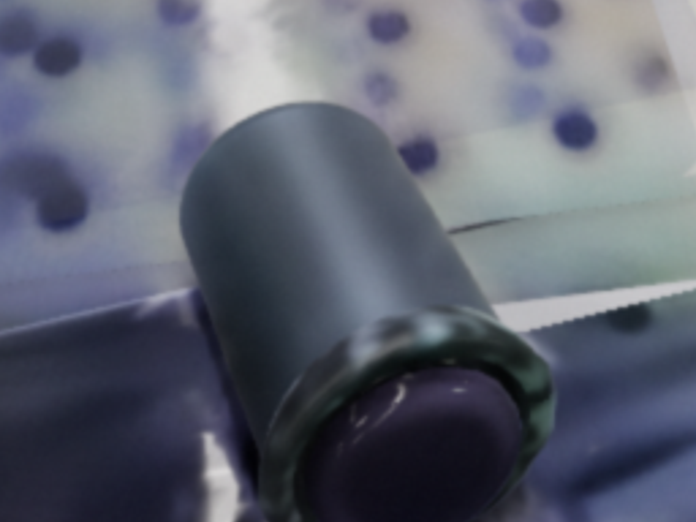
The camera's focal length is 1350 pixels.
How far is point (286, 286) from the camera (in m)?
0.290
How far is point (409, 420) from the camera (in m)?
0.271
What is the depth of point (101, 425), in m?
0.322
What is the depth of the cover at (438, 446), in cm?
27.4
